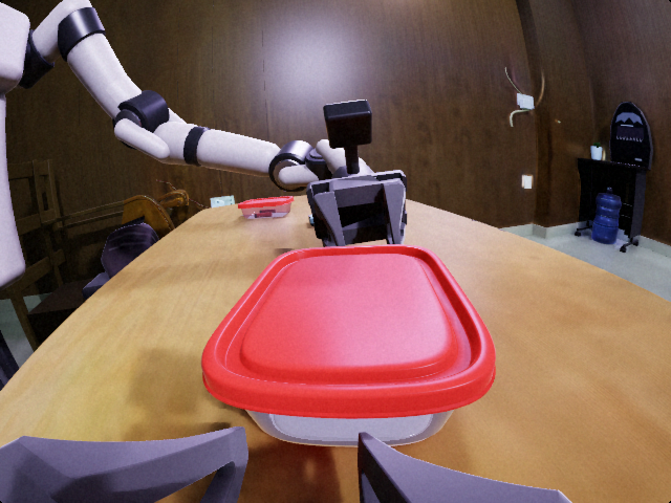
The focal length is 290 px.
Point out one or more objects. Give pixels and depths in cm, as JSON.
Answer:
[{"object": "red lid", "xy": [384, 332], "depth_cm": 11.3}, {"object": "clear box", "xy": [279, 209], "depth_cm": 62.9}]

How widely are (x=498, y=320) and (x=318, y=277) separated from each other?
0.140 meters

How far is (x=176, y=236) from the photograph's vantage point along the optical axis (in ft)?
1.817

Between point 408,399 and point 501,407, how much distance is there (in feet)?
0.268

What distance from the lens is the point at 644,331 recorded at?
0.127 m

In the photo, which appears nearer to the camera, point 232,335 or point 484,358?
point 484,358

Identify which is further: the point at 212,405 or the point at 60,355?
the point at 60,355

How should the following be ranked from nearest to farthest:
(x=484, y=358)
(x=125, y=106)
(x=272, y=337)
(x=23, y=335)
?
(x=484, y=358), (x=272, y=337), (x=125, y=106), (x=23, y=335)

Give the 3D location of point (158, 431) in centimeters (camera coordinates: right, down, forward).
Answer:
(-9.3, 9.4, 11.1)

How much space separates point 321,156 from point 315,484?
0.336 m

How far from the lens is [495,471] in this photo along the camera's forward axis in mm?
82

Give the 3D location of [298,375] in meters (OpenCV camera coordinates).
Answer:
(-0.013, 0.044, 0.094)

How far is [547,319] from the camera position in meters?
0.178

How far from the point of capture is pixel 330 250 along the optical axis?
218 millimetres

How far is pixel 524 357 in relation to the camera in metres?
0.146

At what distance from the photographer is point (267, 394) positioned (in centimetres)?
8.1

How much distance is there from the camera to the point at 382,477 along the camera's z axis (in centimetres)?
4.4

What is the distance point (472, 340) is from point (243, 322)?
10.5cm
